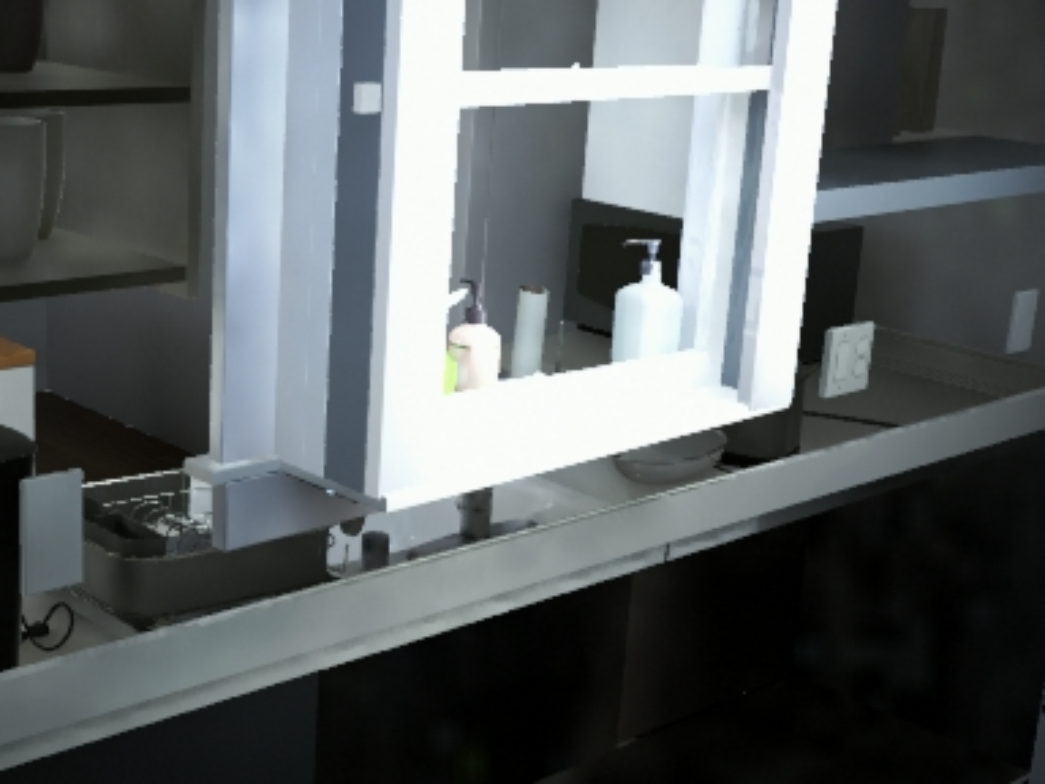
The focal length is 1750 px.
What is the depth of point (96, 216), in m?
2.11
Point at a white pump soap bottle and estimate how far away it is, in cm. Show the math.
Pixel: (654, 322)
Edge pixels: (615, 302), (682, 302)
Apparent size = 682 - 615 = 67 px
Actual size ≈ 9.6 cm
Depth = focal length * actual size / apparent size = 1750 * 9.6 / 67 = 250.7 cm
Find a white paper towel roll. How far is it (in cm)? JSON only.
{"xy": [529, 322], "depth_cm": 301.6}
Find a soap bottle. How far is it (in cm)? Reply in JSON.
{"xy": [474, 355], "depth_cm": 226.3}
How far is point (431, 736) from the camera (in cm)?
335.6
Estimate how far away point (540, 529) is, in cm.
246.9
